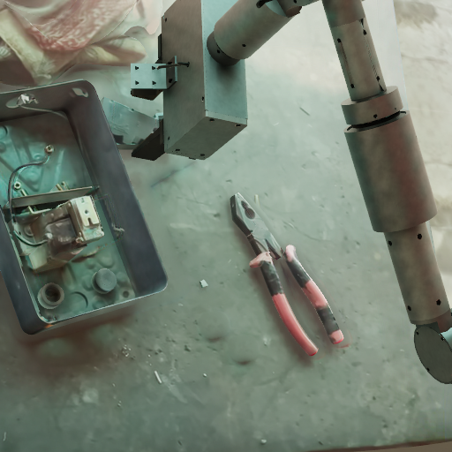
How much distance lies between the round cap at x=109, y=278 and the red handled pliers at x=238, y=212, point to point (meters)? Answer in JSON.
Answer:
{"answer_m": 0.18}
